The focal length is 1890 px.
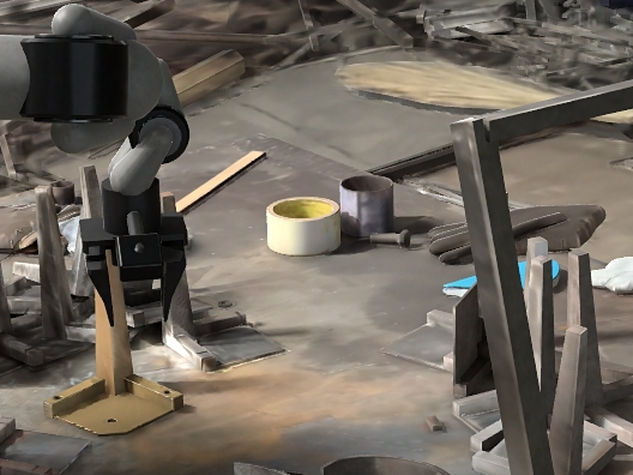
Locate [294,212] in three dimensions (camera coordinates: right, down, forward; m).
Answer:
(-0.032, -0.035, 2.702)

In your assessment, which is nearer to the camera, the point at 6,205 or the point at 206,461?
the point at 206,461

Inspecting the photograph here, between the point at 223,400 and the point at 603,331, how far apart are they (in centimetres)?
49.5

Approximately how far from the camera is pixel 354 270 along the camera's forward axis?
2575 millimetres

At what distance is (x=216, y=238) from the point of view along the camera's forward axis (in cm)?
271.0

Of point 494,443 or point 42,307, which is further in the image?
point 42,307

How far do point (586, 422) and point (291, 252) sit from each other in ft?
2.210

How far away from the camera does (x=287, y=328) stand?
239.4cm

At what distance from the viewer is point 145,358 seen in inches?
91.24

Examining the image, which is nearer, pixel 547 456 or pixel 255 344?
pixel 547 456

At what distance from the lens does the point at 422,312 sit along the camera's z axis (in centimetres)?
243.0

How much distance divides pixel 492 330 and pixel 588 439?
1.373 feet

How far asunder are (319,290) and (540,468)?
847 millimetres

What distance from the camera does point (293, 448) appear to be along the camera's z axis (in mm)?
2078

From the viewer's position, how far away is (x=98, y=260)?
6.030 feet

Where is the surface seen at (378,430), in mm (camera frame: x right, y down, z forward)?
(69, 214, 2115)

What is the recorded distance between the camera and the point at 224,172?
9.744 ft

